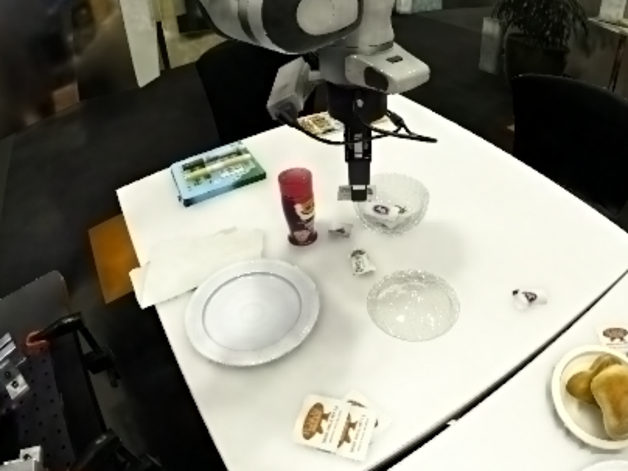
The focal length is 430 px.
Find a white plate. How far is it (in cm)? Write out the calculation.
Location: (247, 316)
Edge pixels: (184, 311), (318, 311)
Size in the image = 318 - 184 = 134 px
Actual size ≈ 18.8 cm
Depth = focal length * actual size / size in the image = 430 * 18.8 / 134 = 60.3 cm
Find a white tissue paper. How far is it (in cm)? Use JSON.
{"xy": [216, 251], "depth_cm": 67.6}
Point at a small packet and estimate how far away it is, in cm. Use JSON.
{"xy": [316, 431], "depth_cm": 45.9}
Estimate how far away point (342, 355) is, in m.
0.535
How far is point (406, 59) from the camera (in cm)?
43.0
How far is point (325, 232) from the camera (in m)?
0.697
